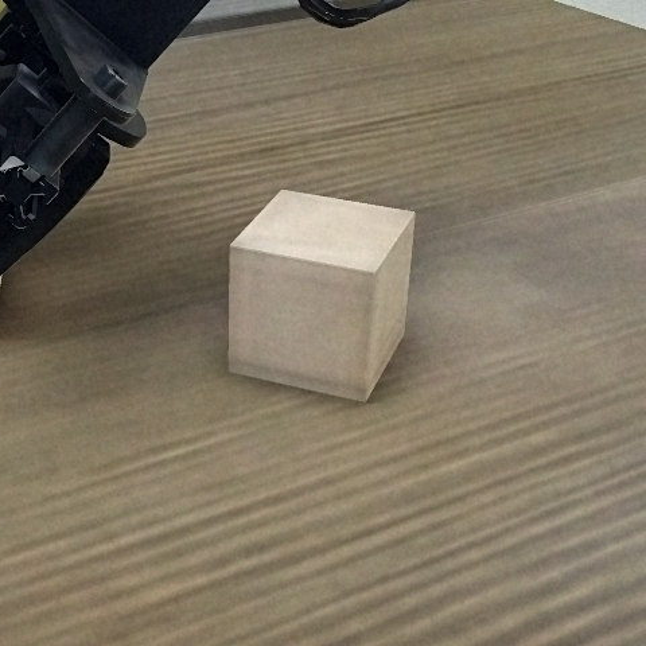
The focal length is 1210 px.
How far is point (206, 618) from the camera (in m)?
0.181
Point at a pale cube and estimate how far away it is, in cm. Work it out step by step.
Location: (325, 320)
Edges: (300, 388), (332, 198)
Size in the image = √((332 - 300)² + (388 - 198)²) = 193 px
Physical size ≈ 3.9 cm
Depth = focal length × physical size / size in the image = 1210 × 3.9 / 193 = 24.5 cm
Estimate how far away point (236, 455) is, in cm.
21.7
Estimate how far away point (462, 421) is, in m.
0.226
